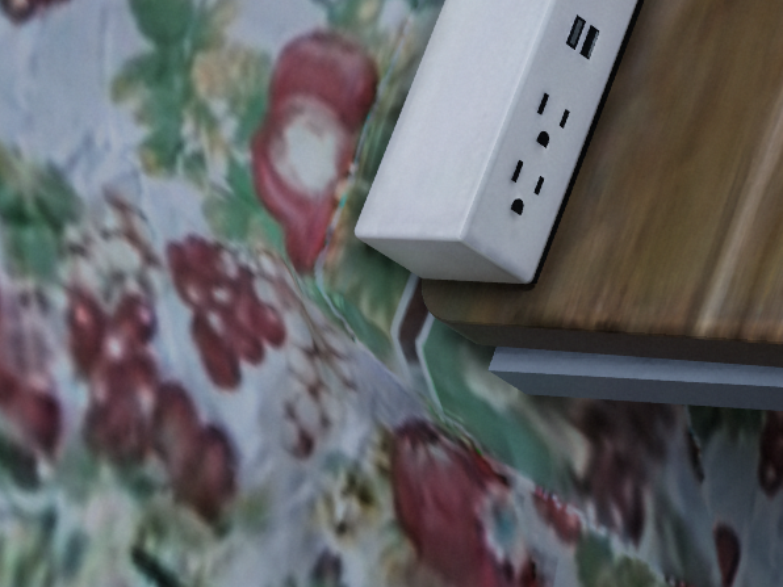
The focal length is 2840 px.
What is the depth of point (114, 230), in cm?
104.7
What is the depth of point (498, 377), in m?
1.206
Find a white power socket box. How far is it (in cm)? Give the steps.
Position in the image: (503, 121)
Endpoints: (418, 70), (590, 139)
Apparent size = √((590 − 418)² + (139 − 70)²) = 185 px
Physical size ≈ 8.0 cm
Depth = focal length × physical size ÷ apparent size = 2840 × 8.0 ÷ 185 = 122.8 cm
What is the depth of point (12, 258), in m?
1.004
